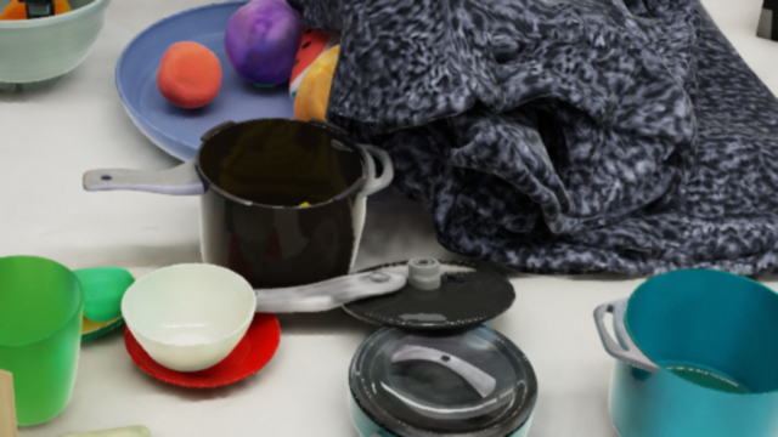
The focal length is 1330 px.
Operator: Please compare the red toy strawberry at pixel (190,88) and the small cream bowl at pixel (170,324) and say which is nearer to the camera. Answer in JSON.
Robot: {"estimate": "small cream bowl"}
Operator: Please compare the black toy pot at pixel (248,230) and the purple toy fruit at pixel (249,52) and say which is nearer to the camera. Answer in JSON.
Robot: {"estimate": "black toy pot"}
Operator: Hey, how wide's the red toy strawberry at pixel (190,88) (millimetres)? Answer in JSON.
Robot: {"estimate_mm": 50}
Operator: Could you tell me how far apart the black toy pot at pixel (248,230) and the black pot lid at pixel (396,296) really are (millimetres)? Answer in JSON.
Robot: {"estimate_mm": 105}
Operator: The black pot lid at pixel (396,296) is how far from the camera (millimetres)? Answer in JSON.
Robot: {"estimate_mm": 857}
